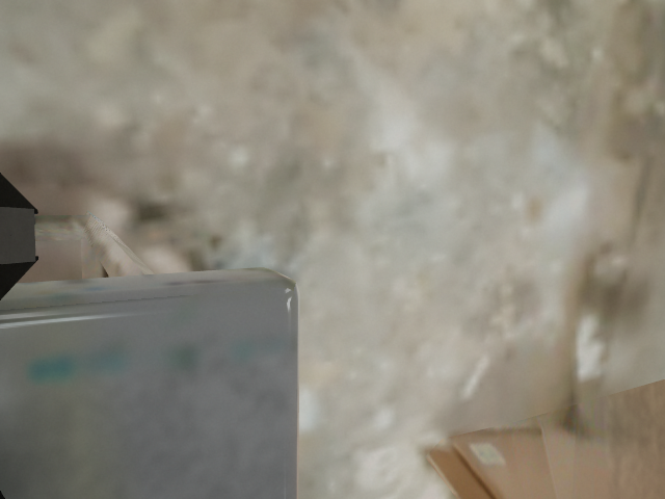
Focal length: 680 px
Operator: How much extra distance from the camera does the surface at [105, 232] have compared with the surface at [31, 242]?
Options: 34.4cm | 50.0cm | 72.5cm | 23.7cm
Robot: 50.0cm
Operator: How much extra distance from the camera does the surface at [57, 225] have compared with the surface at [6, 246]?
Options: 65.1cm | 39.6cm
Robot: 65.1cm
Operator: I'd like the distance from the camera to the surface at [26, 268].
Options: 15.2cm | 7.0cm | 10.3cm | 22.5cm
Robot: 15.2cm
